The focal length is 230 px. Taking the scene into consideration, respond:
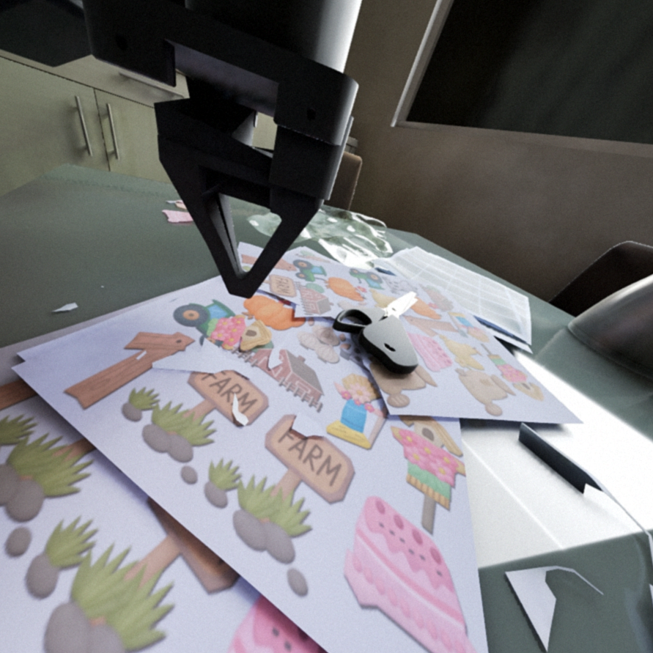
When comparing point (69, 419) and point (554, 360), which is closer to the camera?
point (69, 419)

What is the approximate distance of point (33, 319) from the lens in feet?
0.38

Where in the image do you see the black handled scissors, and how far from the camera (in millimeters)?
(398, 353), 173 millimeters

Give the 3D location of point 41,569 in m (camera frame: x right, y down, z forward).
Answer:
(-0.081, 0.068, 0.060)

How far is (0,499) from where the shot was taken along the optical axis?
66mm

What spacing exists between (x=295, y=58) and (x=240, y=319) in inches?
5.41

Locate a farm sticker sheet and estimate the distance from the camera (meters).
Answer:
(488, 388), 0.197 meters

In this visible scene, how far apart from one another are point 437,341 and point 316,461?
17.2 cm

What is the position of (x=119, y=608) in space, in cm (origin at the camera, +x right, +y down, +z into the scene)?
(-5.8, 7.8, 6.1)

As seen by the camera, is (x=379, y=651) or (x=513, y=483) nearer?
(x=379, y=651)

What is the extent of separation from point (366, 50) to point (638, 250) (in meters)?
1.57

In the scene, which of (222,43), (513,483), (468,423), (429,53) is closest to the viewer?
(222,43)

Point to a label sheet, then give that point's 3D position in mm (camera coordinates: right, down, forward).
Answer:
(486, 303), at (247, -40, 377)

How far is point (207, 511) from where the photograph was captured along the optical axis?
0.08m

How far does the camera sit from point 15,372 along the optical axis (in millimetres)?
93

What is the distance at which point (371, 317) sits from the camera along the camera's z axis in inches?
8.02

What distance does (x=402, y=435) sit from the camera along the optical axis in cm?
13.5

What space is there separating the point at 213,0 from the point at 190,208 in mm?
62

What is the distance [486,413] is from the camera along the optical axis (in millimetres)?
170

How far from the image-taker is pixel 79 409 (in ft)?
0.29
